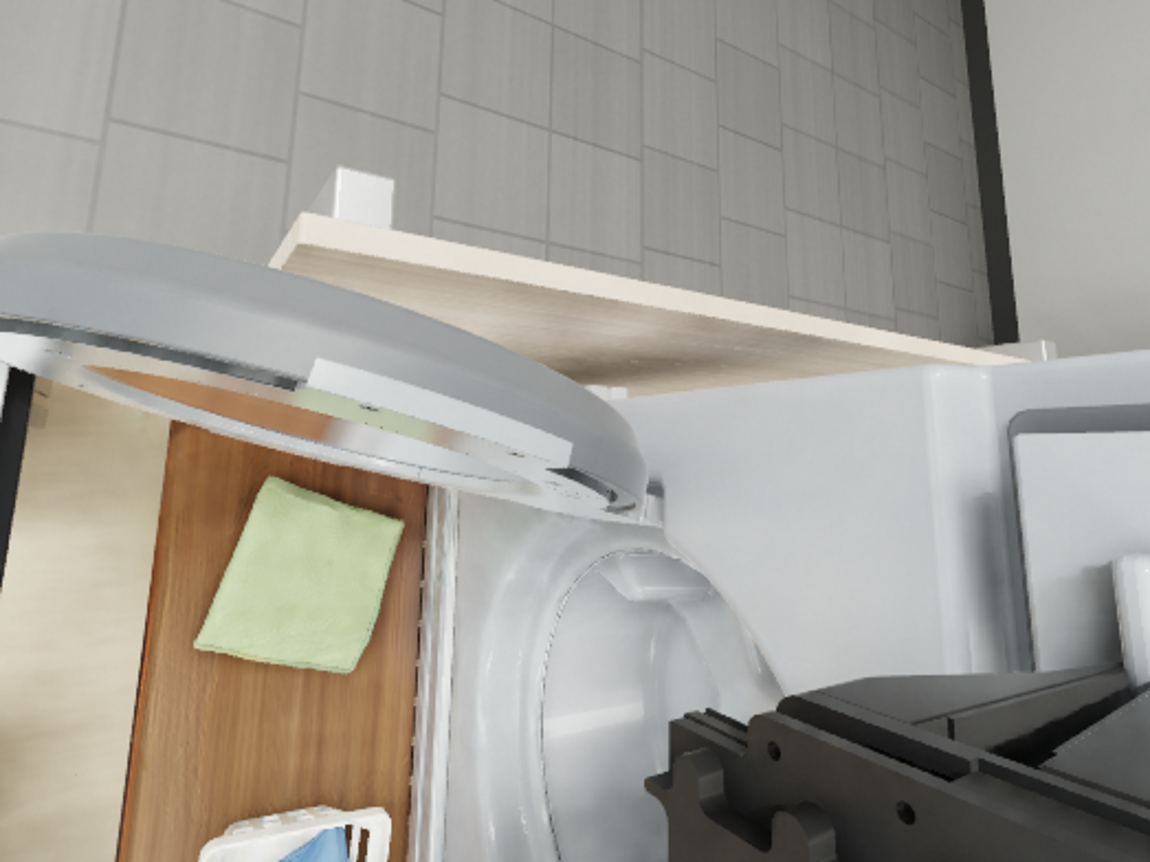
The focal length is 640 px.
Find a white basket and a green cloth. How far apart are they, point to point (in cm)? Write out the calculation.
White basket: pixel (242, 838), depth: about 34.5 cm
Green cloth: pixel (341, 561), depth: about 44.1 cm
Offset in the image plane: about 11.8 cm
Depth offset = 44.1 - 34.5 = 9.6 cm
Total distance = sqrt(offset in the image plane^2 + depth offset^2) = sqrt(11.8^2 + 9.6^2) = 15.2 cm
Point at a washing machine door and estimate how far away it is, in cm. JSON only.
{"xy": [3, 293], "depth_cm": 14.1}
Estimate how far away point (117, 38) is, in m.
1.177
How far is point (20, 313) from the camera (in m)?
0.138
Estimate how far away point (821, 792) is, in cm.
8.9
